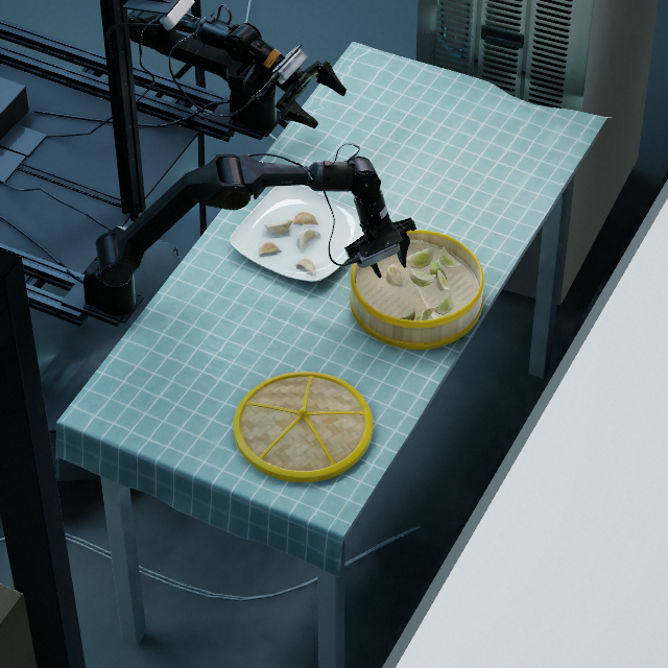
1. Please determine how far apart the yellow rimmed steamer lid at 312,408 and the yellow rimmed steamer basket at 386,330 are. Use metres.
0.24 m.
2. What distance is the yellow rimmed steamer basket at 386,330 from the camera at, in metres?
4.10 m.
3. The yellow rimmed steamer lid at 312,408 — depth, in metres?
3.97 m.
4. What's the distance to the spot at pixel 287,247 from the camera position, in metres?
4.29 m.
5. Let me know whether the spot at pixel 429,179 is farther from the camera than 2 m. Yes or no?
Yes.
6. Checking: how far is the spot at pixel 460,260 from my camera right now, in metres?
4.23 m.
7. I need the actual distance from the spot at pixel 429,179 to the spot at pixel 460,260, not the on-screen one. Use metres.
0.28 m.
